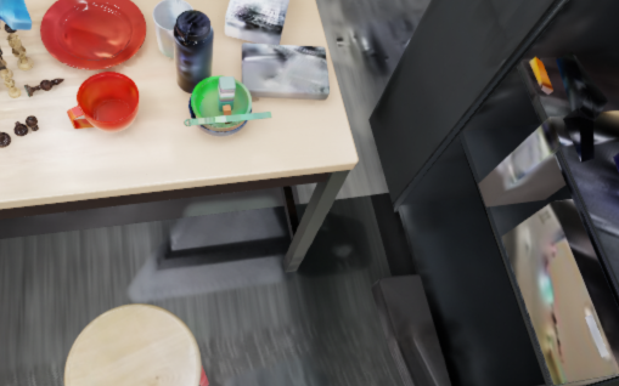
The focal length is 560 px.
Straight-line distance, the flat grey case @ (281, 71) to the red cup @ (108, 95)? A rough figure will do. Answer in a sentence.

It's about 0.4 m.

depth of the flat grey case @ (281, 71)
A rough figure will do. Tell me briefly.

Somewhere near 1.4 m.

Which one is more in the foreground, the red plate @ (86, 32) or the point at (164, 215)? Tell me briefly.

Should be the red plate @ (86, 32).

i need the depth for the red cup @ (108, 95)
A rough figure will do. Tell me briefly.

1.3 m, roughly.

